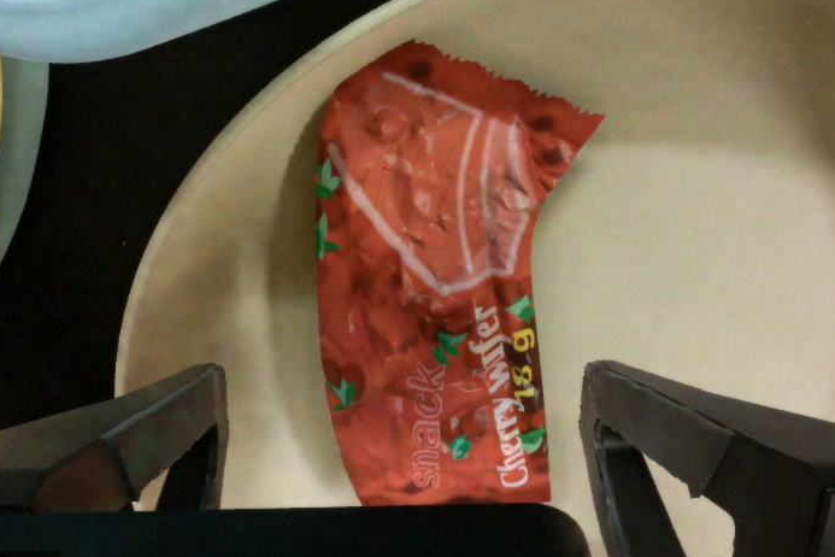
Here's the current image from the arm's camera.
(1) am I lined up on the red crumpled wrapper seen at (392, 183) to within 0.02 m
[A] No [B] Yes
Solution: A
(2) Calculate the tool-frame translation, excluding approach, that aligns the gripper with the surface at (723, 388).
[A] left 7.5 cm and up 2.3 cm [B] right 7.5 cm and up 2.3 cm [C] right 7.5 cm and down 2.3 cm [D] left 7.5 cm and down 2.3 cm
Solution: C
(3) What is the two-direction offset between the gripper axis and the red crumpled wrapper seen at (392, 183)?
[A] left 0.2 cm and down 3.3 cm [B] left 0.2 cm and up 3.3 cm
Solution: B
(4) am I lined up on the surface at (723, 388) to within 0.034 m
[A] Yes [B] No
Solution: B
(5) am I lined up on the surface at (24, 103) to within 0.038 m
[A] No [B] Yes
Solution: A
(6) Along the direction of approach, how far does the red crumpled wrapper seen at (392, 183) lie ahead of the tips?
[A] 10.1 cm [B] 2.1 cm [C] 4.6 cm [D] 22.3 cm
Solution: B
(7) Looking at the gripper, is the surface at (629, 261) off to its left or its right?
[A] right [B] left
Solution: A
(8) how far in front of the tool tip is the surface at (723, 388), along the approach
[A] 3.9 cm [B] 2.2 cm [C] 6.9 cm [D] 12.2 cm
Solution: A
